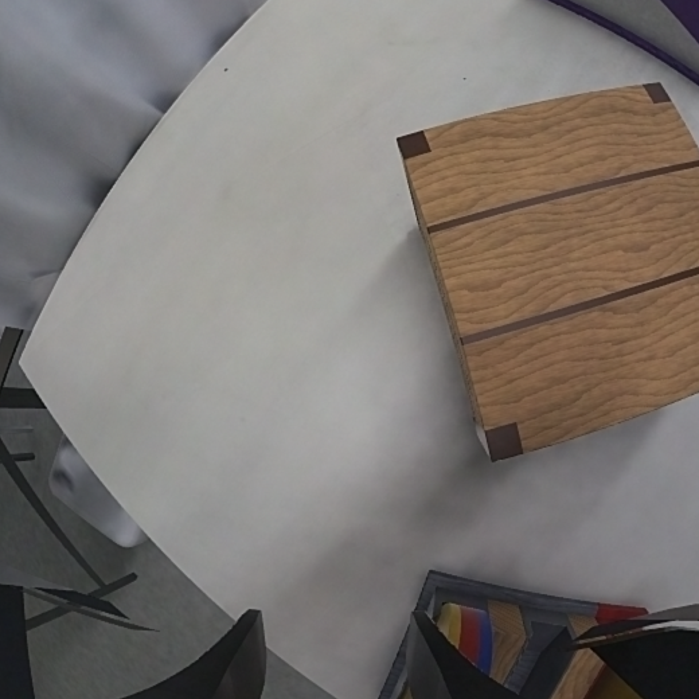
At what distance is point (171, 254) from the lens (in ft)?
0.99

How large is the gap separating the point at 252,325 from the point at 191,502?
131 millimetres

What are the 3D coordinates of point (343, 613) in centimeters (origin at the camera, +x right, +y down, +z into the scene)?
(-0.4, 17.1, 24.6)

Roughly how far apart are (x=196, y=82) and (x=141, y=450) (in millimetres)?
313

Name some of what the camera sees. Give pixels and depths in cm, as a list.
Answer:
- crate (651, 311): 13.6 cm

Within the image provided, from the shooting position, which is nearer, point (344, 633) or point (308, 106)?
point (344, 633)

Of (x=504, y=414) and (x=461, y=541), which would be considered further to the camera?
(x=461, y=541)

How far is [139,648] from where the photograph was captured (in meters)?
1.11

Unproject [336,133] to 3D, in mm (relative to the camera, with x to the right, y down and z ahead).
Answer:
(-9, -151, 278)

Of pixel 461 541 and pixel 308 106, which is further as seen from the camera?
pixel 308 106

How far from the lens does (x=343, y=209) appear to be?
0.890ft

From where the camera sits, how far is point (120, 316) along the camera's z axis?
12.11 inches

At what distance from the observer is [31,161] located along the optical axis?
0.803 feet

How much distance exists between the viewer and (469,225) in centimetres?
15.5

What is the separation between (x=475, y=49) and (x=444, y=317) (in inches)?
8.20

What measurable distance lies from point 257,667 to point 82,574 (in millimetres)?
1585

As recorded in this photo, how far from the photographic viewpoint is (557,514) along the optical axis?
22.3 centimetres

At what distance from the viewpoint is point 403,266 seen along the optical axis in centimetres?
25.8
